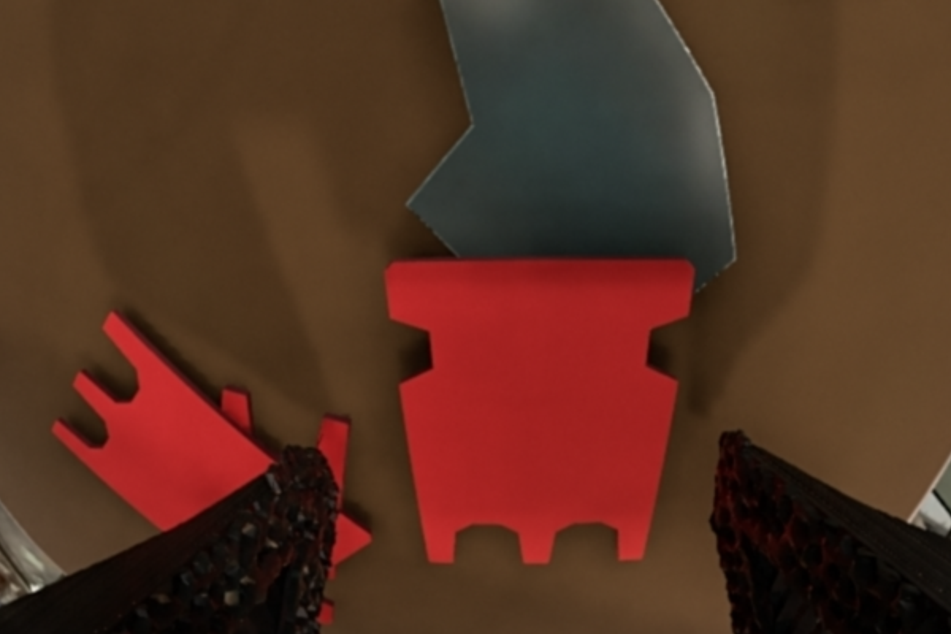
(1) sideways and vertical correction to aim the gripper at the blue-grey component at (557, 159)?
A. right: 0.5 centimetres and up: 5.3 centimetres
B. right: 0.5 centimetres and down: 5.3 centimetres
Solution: A. right: 0.5 centimetres and up: 5.3 centimetres
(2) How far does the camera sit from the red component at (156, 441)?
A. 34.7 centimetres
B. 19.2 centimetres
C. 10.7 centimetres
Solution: C. 10.7 centimetres
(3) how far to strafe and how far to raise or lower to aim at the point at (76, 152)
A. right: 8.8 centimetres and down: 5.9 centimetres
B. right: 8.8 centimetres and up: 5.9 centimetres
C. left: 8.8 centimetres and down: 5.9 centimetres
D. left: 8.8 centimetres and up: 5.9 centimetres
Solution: D. left: 8.8 centimetres and up: 5.9 centimetres
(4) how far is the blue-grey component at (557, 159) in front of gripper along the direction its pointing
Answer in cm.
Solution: 1.2 centimetres.
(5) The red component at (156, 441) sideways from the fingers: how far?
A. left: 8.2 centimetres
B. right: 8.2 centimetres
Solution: A. left: 8.2 centimetres
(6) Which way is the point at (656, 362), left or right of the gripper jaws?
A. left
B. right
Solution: B. right
